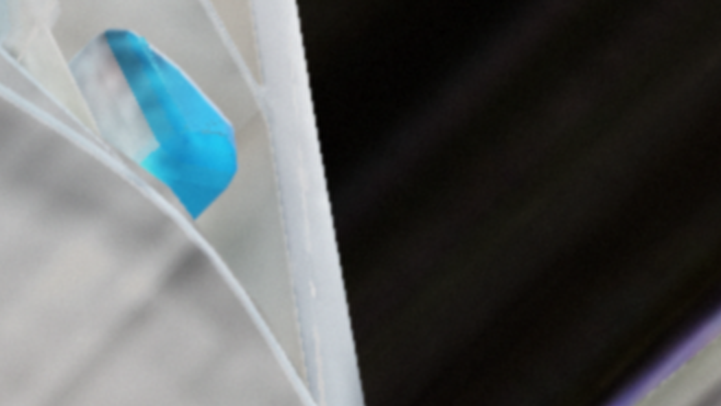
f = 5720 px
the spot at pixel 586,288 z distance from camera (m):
1.50
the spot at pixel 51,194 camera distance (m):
0.67
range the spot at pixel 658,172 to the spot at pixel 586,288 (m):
0.04
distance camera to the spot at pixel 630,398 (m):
1.52
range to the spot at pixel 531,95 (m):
1.46
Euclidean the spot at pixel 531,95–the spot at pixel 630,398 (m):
0.10
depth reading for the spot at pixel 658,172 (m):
1.48
